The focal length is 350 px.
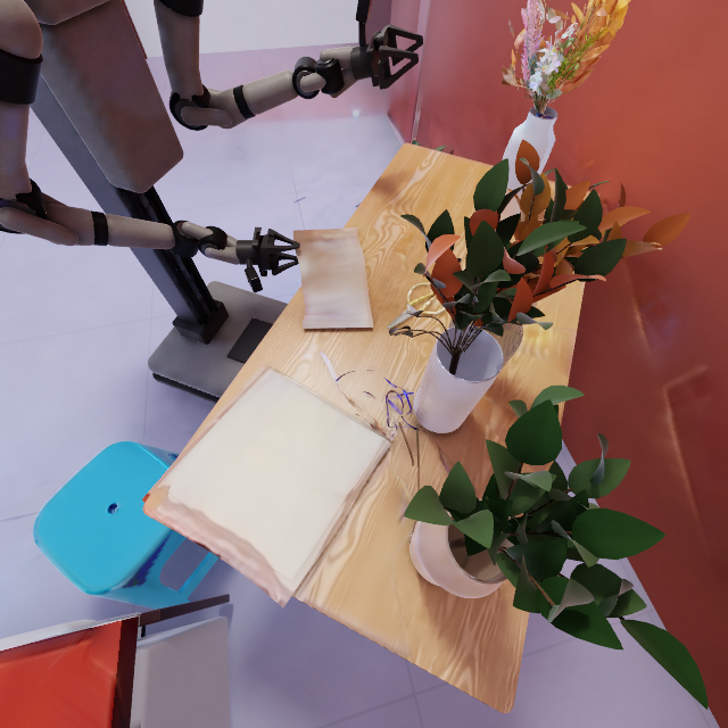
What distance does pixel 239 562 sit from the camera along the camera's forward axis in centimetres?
52.3

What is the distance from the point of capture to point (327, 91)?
0.782 meters

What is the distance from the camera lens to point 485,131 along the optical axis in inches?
58.79

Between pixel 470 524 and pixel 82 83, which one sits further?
pixel 82 83

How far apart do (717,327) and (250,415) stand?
40.97 inches

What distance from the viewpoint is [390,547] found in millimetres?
540

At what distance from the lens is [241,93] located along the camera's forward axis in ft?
2.645

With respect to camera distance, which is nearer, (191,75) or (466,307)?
(466,307)

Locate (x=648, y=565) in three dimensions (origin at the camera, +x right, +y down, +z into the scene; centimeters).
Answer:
(91.0, 64.5, 111.8)

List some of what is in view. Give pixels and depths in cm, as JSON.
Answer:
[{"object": "dark green leafy branches", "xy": [582, 529], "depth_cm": 23.2}, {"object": "flower bouquet", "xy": [553, 67], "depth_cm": 63.2}, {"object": "wrapping paper sheet", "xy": [173, 503], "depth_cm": 56.1}]

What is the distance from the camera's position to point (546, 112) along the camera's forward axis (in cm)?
76.1

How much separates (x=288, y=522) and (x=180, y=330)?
1.030 m

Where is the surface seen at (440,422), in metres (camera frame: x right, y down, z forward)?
(0.129, 0.098, 0.587)

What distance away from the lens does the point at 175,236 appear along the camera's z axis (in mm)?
764

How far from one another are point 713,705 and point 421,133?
268.5 centimetres

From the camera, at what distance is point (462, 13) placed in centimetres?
148.2

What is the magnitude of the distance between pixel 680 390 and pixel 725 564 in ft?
1.477

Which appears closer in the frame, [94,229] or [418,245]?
[94,229]
